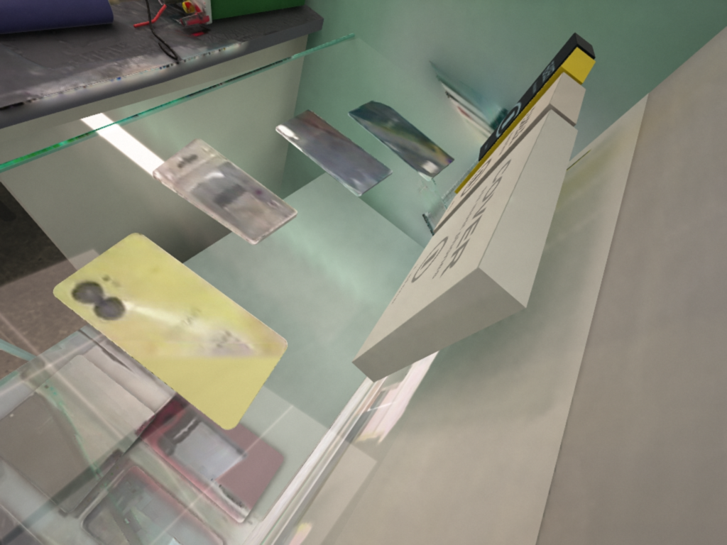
measured depth of the translucent phone cover at (253, 208): 33.3 cm
camera depth of the yellow phone cover at (149, 304): 25.5 cm
camera-to-surface at (33, 13) distance: 34.4 cm
range offset the surface at (723, 64) behind the surface at (512, 267): 14.2 cm
